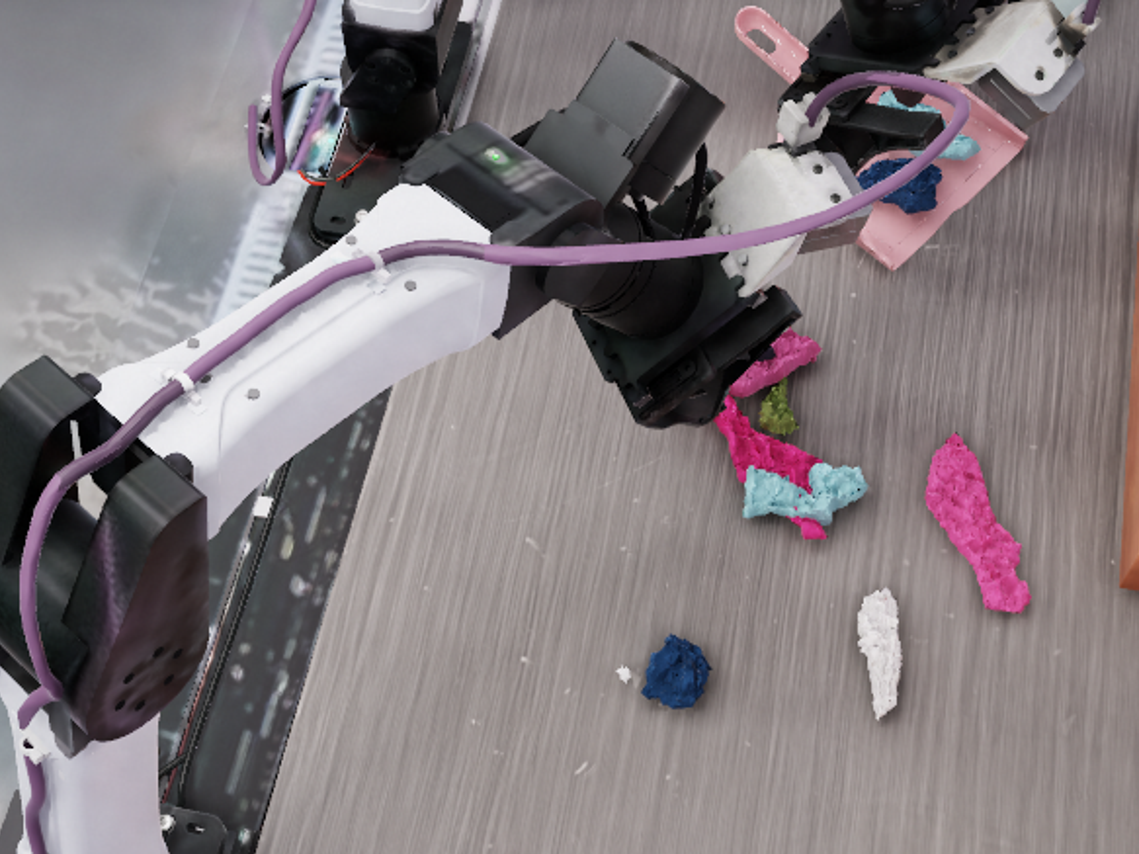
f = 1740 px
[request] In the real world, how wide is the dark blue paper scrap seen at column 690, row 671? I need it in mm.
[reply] 36 millimetres
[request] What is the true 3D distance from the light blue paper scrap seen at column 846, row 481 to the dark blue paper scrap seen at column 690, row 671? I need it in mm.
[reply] 158 millimetres
